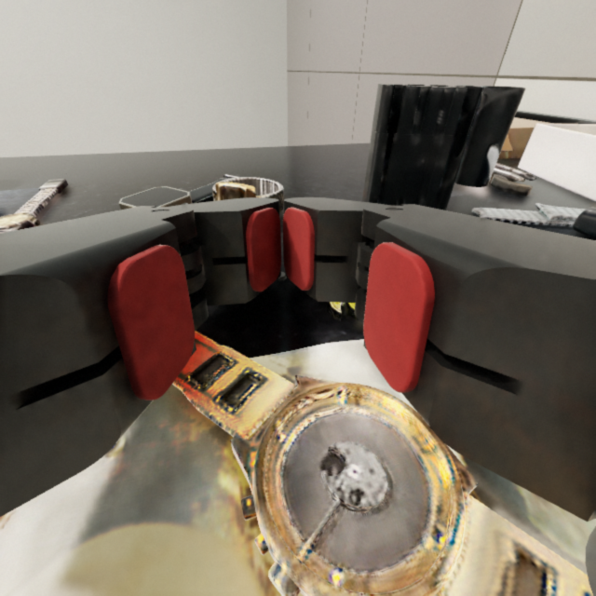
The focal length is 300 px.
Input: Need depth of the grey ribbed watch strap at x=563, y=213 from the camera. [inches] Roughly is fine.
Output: 9 inches.
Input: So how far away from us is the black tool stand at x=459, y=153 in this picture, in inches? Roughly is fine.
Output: 8 inches.
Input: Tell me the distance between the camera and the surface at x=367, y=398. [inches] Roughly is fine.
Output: 4 inches.
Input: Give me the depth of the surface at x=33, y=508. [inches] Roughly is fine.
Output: 3 inches.
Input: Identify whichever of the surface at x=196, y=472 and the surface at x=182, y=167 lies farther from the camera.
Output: The surface at x=182, y=167.
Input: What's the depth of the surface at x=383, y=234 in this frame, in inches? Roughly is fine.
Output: 3 inches.
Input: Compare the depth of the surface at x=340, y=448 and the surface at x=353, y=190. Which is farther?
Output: The surface at x=353, y=190.
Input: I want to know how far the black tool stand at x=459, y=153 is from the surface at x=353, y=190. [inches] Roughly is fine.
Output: 4 inches.
